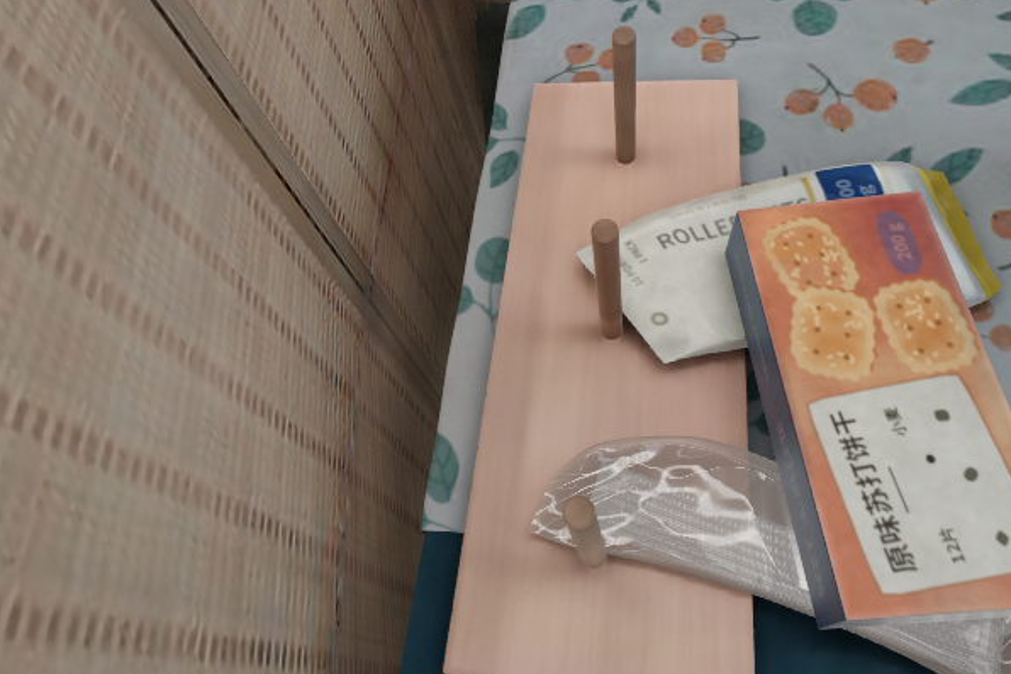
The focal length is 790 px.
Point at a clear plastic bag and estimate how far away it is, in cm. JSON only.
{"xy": [677, 496], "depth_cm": 41.0}
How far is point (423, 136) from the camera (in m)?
1.019
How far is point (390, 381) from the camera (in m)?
0.798
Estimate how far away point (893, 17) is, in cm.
58.7
